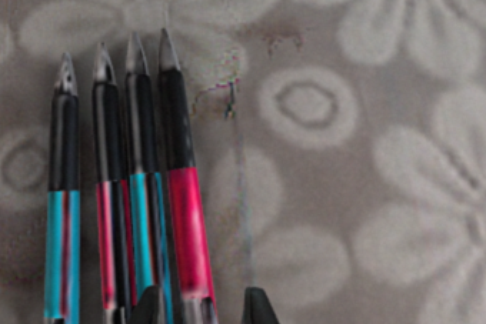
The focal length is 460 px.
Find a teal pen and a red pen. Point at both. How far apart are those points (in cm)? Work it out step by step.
Teal pen: at (56, 254), depth ≈ 14.3 cm
Red pen: at (120, 294), depth ≈ 14.0 cm
Difference across the image ≈ 2.4 cm
Depth difference = 14.3 - 14.0 = 0.3 cm
Total distance = sqrt(difference across the image^2 + depth difference^2) = sqrt(2.4^2 + 0.3^2) = 2.4 cm
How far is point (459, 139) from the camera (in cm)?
15.4
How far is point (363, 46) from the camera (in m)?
0.163
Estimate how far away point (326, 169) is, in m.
0.154
